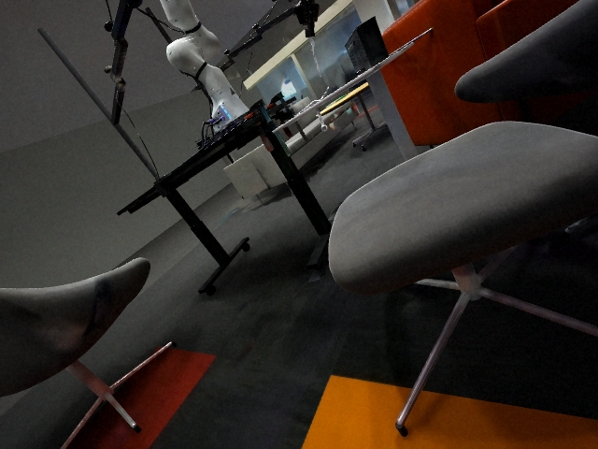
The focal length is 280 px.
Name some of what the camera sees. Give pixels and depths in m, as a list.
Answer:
- grey lounge chair (42, 319): 0.935 m

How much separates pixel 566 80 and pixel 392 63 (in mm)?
927

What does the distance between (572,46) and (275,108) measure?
0.987 metres

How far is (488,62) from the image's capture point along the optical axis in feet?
2.410

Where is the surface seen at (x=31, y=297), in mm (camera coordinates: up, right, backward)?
(-237, -866, -913)

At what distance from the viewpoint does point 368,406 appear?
70.1 cm

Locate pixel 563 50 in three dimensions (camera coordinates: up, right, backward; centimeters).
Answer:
(35.4, 54.2, -57.7)

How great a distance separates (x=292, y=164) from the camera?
1415 millimetres

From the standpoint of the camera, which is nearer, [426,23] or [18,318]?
[18,318]

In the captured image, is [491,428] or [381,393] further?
[381,393]

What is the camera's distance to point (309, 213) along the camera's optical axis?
58.16 inches

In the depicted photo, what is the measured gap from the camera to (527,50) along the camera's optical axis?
62.6 centimetres

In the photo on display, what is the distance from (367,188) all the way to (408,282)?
1.320 feet

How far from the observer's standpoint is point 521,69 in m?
0.668

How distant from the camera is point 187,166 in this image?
4.006ft

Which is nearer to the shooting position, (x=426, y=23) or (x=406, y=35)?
(x=426, y=23)

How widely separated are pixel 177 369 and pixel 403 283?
126.2cm

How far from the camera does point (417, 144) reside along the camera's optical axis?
162.2 centimetres
